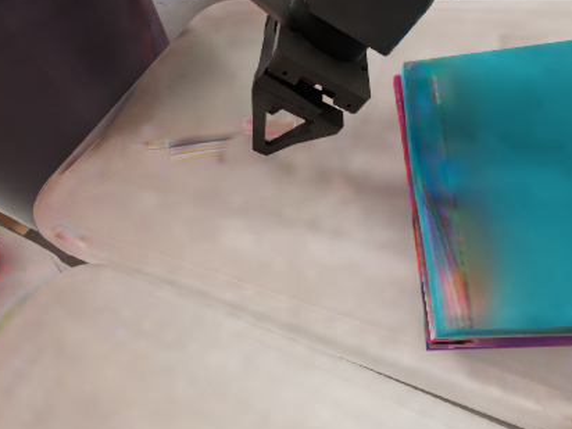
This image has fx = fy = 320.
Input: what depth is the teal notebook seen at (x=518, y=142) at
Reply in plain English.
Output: I'd estimate 198 mm.
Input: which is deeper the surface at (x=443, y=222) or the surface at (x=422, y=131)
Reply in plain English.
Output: I'd go with the surface at (x=422, y=131).
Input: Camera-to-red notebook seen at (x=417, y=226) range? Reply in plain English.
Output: Around 192 mm.
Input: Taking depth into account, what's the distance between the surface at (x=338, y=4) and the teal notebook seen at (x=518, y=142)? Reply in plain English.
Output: I get 134 mm.
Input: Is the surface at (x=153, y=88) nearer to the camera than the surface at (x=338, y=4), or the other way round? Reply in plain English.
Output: The surface at (x=338, y=4), I think.
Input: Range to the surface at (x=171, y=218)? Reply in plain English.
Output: Approximately 252 mm.
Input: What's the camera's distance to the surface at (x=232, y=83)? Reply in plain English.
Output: Its depth is about 349 mm.
